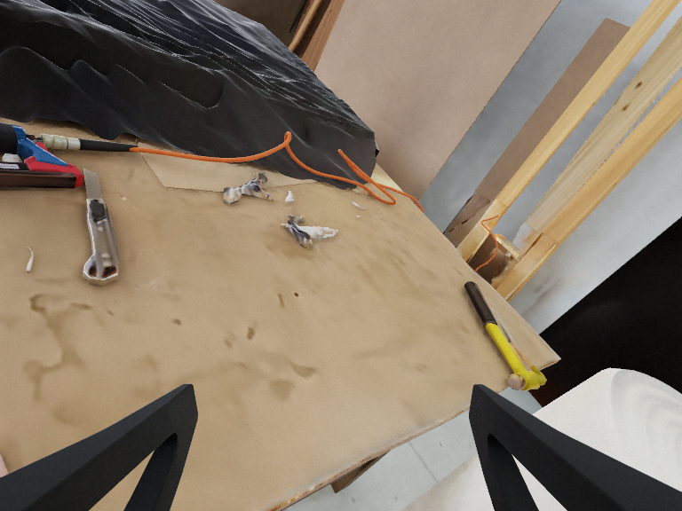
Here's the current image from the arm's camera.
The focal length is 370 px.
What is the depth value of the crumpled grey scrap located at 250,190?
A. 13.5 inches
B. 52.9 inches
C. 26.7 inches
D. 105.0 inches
C
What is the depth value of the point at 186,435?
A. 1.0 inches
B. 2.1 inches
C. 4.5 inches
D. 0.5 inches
C
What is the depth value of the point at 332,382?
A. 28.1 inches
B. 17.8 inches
B
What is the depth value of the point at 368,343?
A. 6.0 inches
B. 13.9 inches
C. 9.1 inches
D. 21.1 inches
D
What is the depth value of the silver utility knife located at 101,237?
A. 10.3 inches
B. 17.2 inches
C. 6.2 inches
B
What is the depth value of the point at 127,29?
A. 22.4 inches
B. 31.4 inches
B
